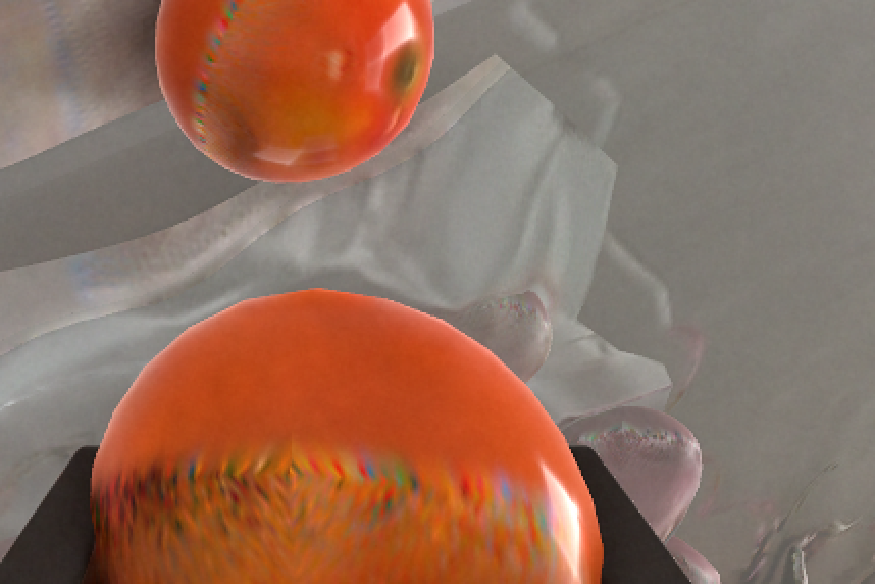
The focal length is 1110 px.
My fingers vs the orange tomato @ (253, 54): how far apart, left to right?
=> 10 millimeters left
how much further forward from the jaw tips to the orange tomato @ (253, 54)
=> 59 millimeters
